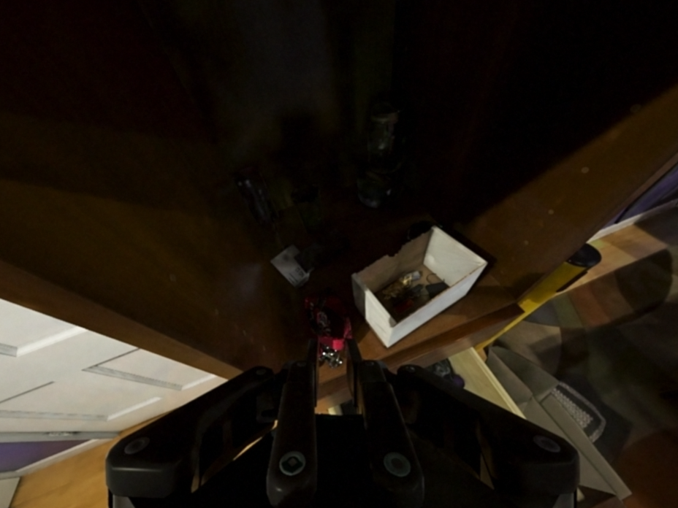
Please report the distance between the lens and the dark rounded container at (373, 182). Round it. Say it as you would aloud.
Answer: forty-four centimetres
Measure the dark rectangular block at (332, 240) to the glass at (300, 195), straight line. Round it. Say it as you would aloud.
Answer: eleven centimetres
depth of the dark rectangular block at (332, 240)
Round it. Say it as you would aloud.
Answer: forty-three centimetres
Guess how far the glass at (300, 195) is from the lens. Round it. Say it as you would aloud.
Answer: forty-three centimetres
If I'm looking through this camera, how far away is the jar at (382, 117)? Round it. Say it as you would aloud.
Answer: thirty-eight centimetres
